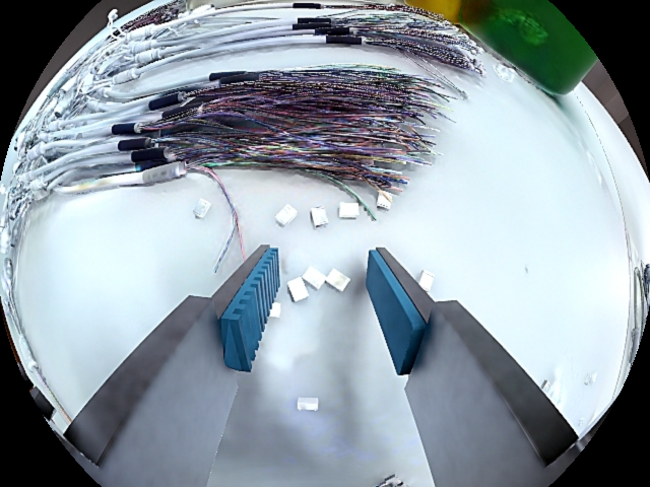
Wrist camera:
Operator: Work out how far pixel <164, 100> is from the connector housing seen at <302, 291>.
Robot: Around 15.6 cm.
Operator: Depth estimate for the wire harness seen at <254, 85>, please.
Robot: I'd estimate 10.9 cm.
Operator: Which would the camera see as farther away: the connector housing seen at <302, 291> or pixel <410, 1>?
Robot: It would be pixel <410, 1>.
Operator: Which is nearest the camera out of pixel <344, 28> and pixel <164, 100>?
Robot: Pixel <164, 100> is nearer the lens.
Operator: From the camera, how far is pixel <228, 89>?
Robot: Looks like 11.2 cm.
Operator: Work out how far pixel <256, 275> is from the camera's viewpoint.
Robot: It's roughly 6.1 cm from the lens.
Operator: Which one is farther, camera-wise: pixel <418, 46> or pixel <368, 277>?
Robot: The more distant is pixel <418, 46>.
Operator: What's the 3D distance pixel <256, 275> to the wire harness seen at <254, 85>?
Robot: About 11.6 cm.
